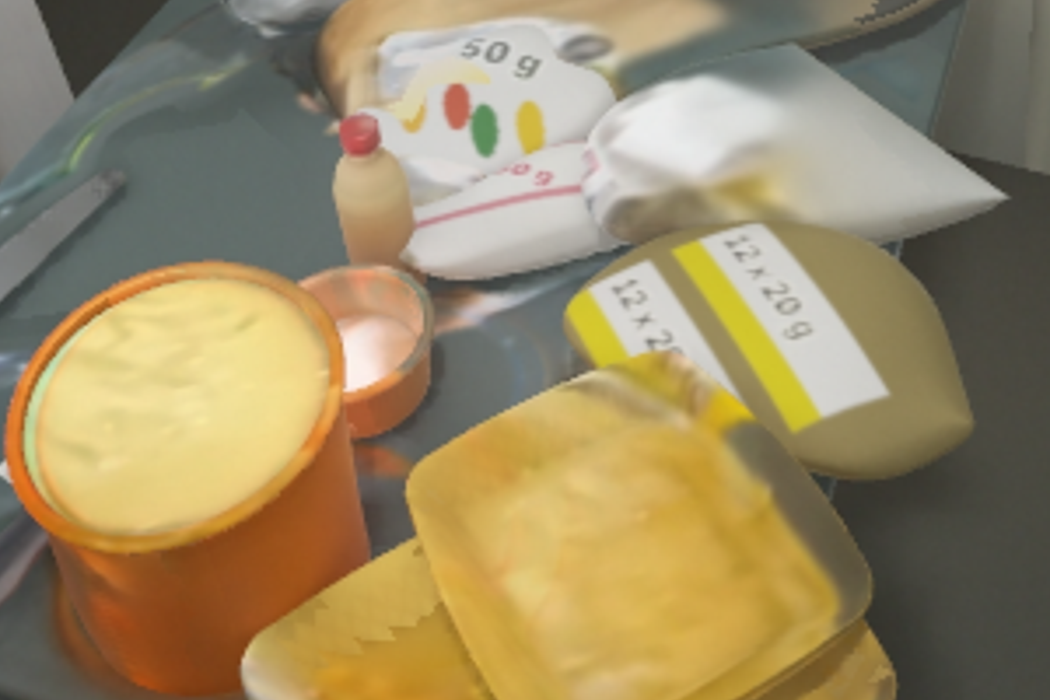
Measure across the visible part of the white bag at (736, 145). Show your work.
True size ~ 26.5 cm
Edges: (585, 145), (937, 145)
Apparent size = 937 - 585 = 352 px
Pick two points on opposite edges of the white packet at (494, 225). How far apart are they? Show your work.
True size ~ 14.5 cm
Edges: (399, 258), (584, 196)
Apparent size = sqrt((584 - 399)**2 + (258 - 196)**2) = 195 px
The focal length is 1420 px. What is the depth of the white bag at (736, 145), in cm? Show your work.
Depth = focal length * true size / apparent size = 1420 * 26.5 / 352 = 106.9 cm
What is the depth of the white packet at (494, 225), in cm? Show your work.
Depth = focal length * true size / apparent size = 1420 * 14.5 / 195 = 105.6 cm
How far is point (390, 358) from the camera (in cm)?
100.1
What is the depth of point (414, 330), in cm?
102.0
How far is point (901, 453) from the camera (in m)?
0.89
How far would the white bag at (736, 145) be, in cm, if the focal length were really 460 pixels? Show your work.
Depth = focal length * true size / apparent size = 460 * 26.5 / 352 = 34.6 cm
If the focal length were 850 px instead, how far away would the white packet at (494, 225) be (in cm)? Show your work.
Depth = focal length * true size / apparent size = 850 * 14.5 / 195 = 63.2 cm
